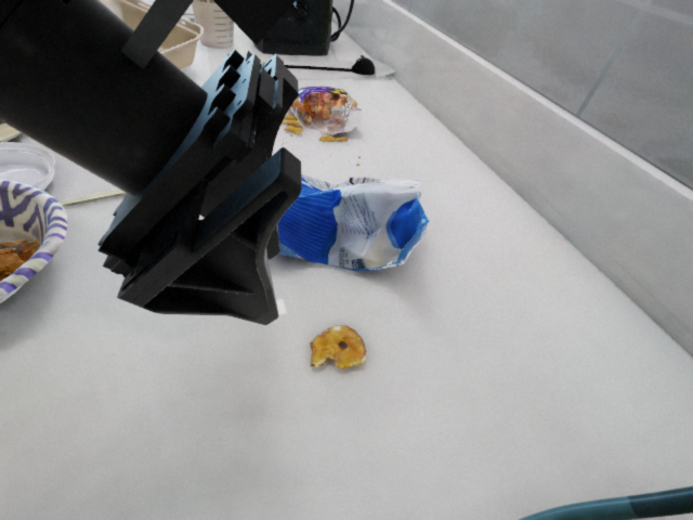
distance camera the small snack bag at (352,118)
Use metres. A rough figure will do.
0.48
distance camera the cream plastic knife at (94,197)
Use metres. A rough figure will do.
0.35
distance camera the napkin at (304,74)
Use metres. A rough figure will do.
0.64
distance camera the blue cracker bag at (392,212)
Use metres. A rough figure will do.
0.32
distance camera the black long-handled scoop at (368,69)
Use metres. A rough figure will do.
0.68
